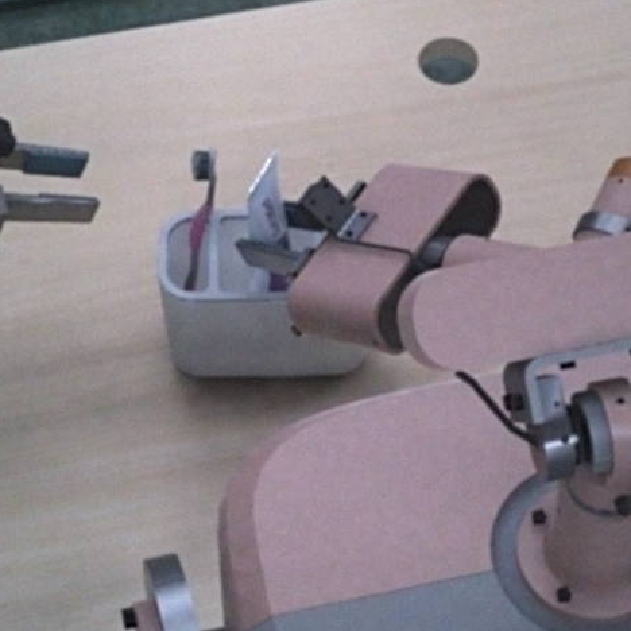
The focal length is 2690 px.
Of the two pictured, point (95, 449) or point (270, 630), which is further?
point (95, 449)

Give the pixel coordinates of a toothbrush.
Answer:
(205, 211)

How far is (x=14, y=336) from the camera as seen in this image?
2022 millimetres

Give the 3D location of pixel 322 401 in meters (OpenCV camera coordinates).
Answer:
(0.005, 0.063, 1.991)

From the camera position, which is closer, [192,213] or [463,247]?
[463,247]

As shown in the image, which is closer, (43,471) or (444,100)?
(43,471)

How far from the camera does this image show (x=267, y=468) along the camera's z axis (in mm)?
1216

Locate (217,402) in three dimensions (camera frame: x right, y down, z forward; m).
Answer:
(-0.072, 0.064, 1.991)

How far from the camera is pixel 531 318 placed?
1080 mm

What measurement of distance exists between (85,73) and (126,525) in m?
0.414

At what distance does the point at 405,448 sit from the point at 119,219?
35.04 inches

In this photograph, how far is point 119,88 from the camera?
2151mm

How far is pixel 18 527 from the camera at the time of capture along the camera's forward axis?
1.933 metres

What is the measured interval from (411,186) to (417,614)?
69.5cm

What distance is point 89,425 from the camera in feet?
6.495

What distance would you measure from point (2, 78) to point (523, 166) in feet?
1.390

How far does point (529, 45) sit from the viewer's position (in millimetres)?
2175

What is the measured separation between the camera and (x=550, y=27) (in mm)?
2185
